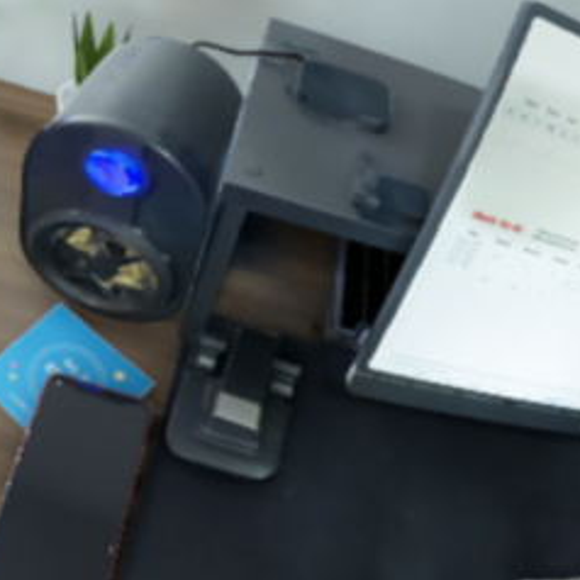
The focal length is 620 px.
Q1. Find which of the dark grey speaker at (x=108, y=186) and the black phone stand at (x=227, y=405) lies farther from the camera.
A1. the black phone stand

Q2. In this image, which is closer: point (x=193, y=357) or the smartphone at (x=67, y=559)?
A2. the smartphone at (x=67, y=559)

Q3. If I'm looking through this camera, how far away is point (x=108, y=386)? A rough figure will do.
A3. 41 cm

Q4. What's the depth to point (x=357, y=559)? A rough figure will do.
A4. 39 cm

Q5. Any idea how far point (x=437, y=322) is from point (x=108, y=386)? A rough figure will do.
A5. 22 cm

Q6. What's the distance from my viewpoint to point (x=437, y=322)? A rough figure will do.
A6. 35 cm

